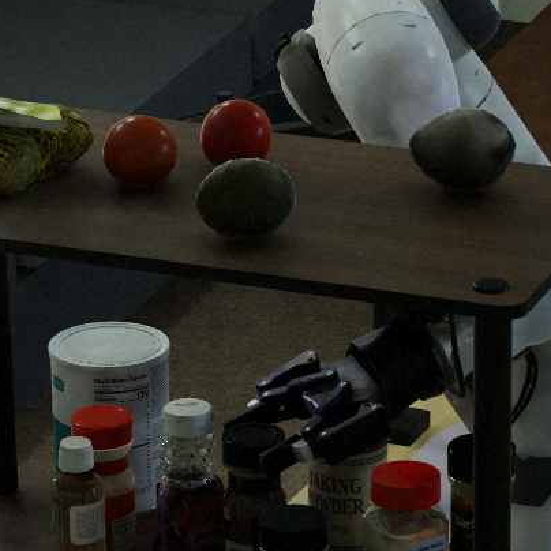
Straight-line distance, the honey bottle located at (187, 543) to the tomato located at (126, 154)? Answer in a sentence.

Measured in 3D, the distance from the honey bottle located at (187, 543) to the tomato located at (126, 154) is 35 cm.

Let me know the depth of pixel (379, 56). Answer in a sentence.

Measured from the camera, pixel (379, 56) is 351 cm away.

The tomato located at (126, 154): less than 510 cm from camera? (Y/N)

Y

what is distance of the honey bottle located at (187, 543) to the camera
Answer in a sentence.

From where the picture was taken, the honey bottle located at (187, 543) is about 329 cm away.

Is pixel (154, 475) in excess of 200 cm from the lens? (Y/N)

Y

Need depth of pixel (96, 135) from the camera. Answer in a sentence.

The photo places pixel (96, 135) at a depth of 329 cm.

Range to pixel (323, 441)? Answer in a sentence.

The camera is separated from pixel (323, 441) by 321 cm.

